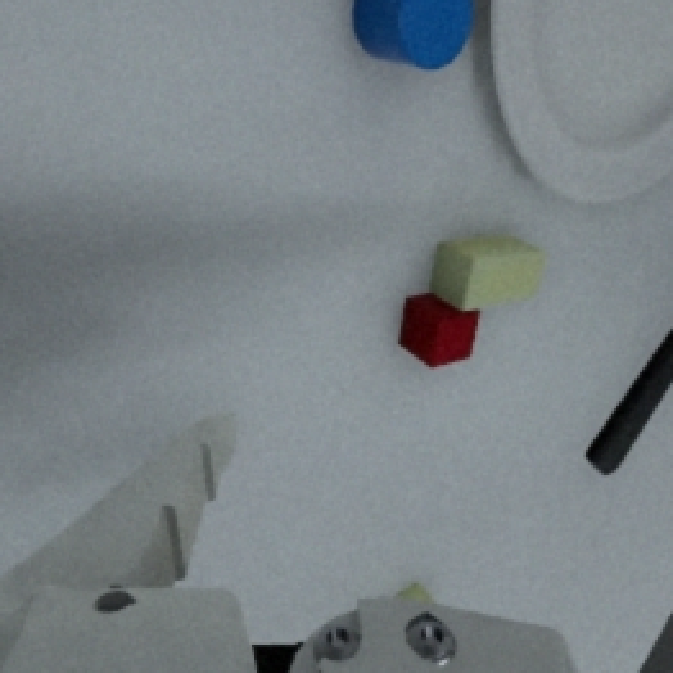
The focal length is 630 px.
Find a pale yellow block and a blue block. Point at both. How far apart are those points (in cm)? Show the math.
Pale yellow block: at (512, 260), depth ≈ 22.9 cm
Blue block: at (389, 8), depth ≈ 16.2 cm
Gap in the image plane ≈ 7.6 cm
Depth gap = 22.9 - 16.2 = 6.7 cm
Straight-line distance = sqrt(gap in the image plane^2 + depth gap^2) = sqrt(7.6^2 + 6.7^2) = 10.1 cm
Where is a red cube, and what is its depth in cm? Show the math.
Pixel: (455, 337)
Edges: (401, 323), (474, 339)
Span in pixels = sqrt((474 - 401)^2 + (339 - 323)^2) = 75 px
Real span ≈ 2.8 cm
Depth = focal length * real span / span in pixels = 630 * 2.8 / 75 = 23.5 cm
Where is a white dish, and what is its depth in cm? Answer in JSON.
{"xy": [622, 80], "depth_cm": 25.1}
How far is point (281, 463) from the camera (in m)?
0.235
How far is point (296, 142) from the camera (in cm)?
18.2
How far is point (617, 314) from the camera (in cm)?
33.1
